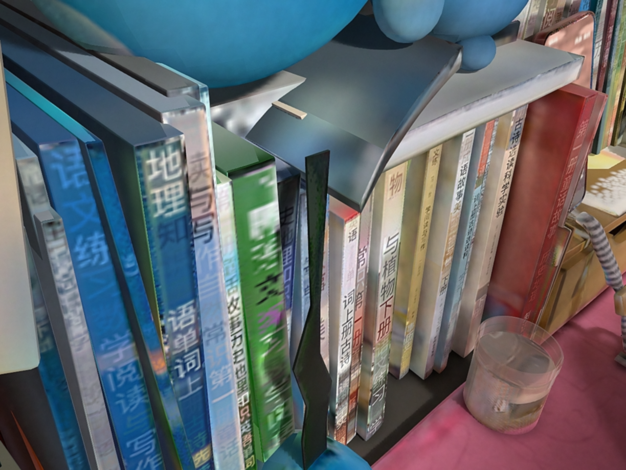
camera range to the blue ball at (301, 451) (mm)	271
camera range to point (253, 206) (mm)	200
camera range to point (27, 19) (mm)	210
